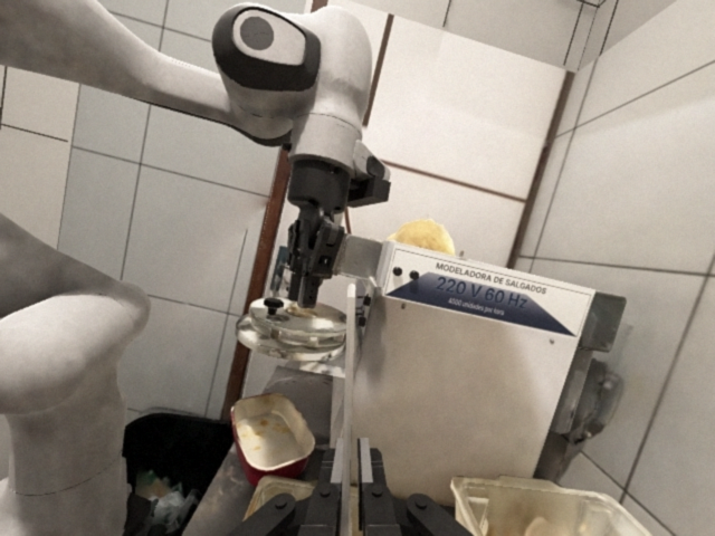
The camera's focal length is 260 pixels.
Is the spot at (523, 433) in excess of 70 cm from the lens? No.
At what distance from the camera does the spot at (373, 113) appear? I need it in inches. Approximately 38.4 in.
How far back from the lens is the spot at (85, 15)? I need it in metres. Approximately 0.267 m.
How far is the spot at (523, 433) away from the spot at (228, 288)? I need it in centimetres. Approximately 99.3 cm.
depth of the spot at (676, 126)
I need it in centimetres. Approximately 62.0 cm.
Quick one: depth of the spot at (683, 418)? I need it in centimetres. Approximately 49.4 cm.
